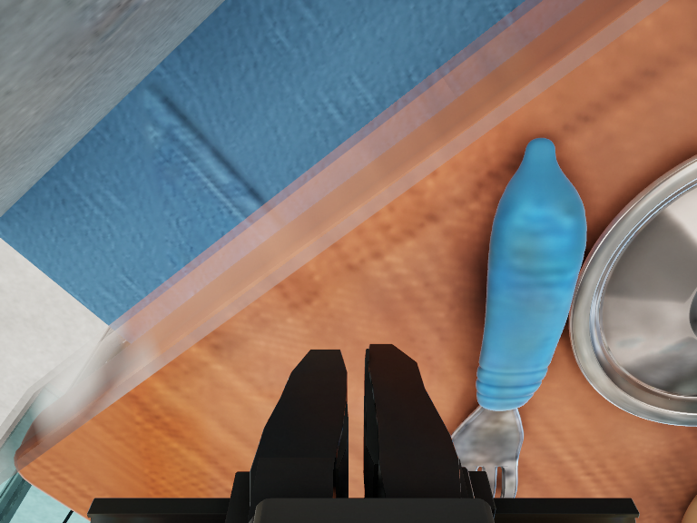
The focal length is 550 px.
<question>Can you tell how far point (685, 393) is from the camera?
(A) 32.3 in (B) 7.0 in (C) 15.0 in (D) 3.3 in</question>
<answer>B</answer>
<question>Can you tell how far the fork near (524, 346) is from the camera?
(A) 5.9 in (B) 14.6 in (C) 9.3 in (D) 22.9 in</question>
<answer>A</answer>
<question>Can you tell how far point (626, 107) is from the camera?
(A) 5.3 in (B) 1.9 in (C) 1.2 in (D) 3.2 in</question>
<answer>A</answer>
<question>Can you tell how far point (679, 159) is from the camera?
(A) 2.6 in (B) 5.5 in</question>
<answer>B</answer>
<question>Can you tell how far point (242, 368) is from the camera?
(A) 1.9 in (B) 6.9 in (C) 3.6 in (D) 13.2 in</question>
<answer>B</answer>
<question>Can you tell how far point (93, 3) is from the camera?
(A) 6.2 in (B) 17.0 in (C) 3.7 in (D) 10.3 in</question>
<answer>A</answer>
